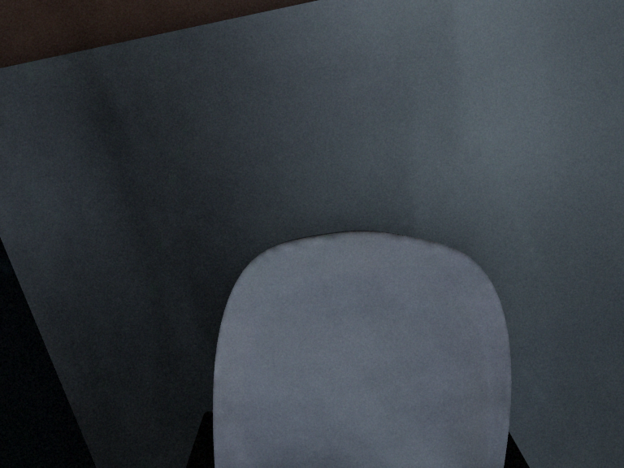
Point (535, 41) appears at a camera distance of 0.113 m.
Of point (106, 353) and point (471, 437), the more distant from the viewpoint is point (106, 353).
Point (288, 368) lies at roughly 0.077 m from the camera.
